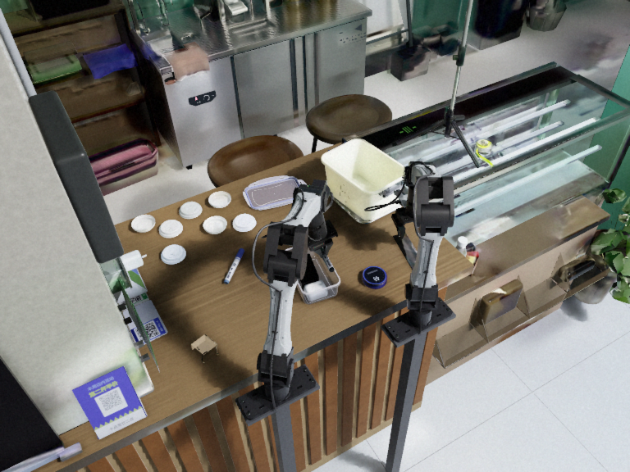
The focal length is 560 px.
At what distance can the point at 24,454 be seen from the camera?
1336 millimetres

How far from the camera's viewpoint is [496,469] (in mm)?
2367

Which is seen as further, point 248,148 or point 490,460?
point 248,148

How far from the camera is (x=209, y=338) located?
1585mm

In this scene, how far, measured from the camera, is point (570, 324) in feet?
9.46

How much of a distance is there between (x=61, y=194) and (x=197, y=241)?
897 mm

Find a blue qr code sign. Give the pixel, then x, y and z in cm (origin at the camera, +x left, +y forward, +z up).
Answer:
(116,390), at (49.0, 138.0, -38.2)

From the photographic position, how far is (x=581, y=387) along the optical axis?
2.63 meters

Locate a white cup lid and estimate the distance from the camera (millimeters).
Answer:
[169,228], 1918 millimeters

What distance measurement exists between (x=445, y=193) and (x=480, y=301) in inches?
45.45

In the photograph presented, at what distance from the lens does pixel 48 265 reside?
1085 millimetres

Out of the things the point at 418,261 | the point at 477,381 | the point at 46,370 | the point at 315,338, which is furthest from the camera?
the point at 477,381

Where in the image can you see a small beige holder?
[199, 344]

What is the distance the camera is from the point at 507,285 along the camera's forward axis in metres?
2.37

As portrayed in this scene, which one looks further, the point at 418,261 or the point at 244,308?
the point at 244,308

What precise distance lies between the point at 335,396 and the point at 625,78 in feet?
6.52

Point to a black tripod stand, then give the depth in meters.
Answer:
(449, 123), 2.139 meters

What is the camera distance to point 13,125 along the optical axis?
2.914ft

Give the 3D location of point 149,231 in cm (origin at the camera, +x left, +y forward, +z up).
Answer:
(57.2, 193.4, 1.6)

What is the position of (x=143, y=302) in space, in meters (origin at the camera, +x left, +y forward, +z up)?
(0.527, 1.711, -0.205)

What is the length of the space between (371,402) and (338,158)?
1000mm
